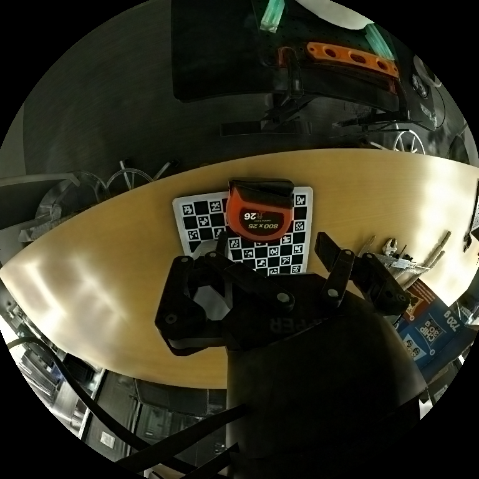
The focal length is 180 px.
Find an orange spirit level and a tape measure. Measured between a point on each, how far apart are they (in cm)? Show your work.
Orange spirit level: at (322, 57), depth ≈ 13.9 cm
Tape measure: at (264, 219), depth ≈ 19.8 cm
Gap in the image plane ≈ 26.5 cm
Depth gap = 19.8 - 13.9 = 5.9 cm
Straight-line distance = √(gap in the image plane² + depth gap²) = √(26.5² + 5.9²) = 27.1 cm
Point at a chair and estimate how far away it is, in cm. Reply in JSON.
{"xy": [78, 191], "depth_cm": 47.2}
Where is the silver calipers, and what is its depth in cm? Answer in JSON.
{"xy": [400, 258], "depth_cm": 27.6}
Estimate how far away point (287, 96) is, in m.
0.196
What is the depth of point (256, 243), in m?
0.265
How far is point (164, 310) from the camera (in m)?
0.071
